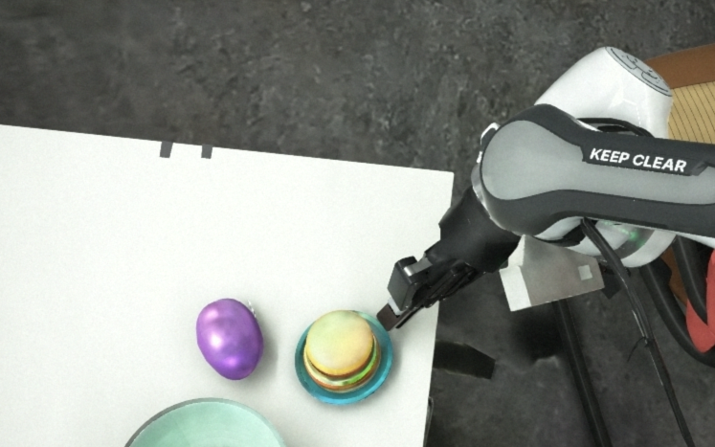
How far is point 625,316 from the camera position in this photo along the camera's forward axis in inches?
76.69

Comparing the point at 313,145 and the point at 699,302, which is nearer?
the point at 699,302

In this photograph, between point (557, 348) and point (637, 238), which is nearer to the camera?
point (637, 238)

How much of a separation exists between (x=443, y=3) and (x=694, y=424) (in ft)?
3.081

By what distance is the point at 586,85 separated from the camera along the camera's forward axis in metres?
0.914

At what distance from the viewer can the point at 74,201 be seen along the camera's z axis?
1.213 m

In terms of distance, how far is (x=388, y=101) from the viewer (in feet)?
7.035

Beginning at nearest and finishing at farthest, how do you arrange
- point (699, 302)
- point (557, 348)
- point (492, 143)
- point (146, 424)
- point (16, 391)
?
1. point (492, 143)
2. point (146, 424)
3. point (16, 391)
4. point (699, 302)
5. point (557, 348)

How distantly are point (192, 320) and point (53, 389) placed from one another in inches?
5.91

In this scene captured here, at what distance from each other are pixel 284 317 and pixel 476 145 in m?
1.023

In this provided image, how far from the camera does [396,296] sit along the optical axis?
1047mm

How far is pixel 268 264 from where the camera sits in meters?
1.172

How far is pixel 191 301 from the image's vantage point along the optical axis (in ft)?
3.806

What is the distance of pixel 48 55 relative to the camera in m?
2.225

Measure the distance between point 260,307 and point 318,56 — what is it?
111.7 centimetres

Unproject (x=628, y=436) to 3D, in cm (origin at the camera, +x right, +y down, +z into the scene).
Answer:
(45.0, 35.5, 186.4)

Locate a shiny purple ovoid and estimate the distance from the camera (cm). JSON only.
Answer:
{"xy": [218, 332], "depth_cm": 107.5}

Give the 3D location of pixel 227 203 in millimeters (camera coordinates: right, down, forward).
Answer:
(-138, -21, 1203)
